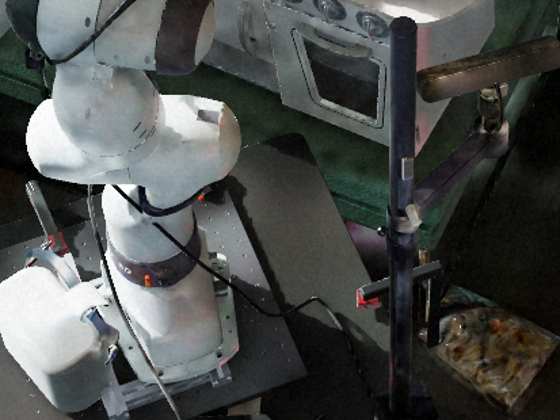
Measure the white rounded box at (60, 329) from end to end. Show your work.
Actual span ≈ 19.2 cm
Endpoints: (14, 275), (108, 387)
Span in pixels = sqrt((108 - 14)^2 + (387 - 275)^2) = 146 px
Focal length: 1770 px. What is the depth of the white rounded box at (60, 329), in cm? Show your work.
Distance = focal length * actual span / span in pixels = 1770 * 19.2 / 146 = 232.8 cm
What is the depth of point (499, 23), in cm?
314.6
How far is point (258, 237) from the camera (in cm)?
251.8
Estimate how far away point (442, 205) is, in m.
2.96
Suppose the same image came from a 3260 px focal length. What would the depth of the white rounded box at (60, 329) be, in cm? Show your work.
Distance = focal length * actual span / span in pixels = 3260 * 19.2 / 146 = 428.7 cm
